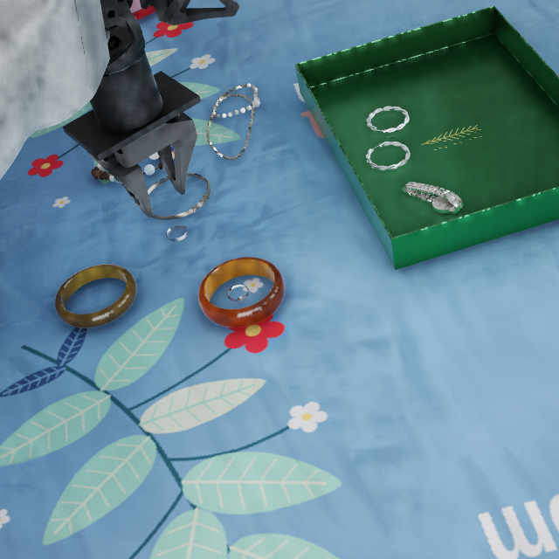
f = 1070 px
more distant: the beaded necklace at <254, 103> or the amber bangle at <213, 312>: the beaded necklace
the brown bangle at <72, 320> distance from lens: 36.2 in
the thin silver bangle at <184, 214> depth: 39.9 in
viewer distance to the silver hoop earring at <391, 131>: 41.1 in
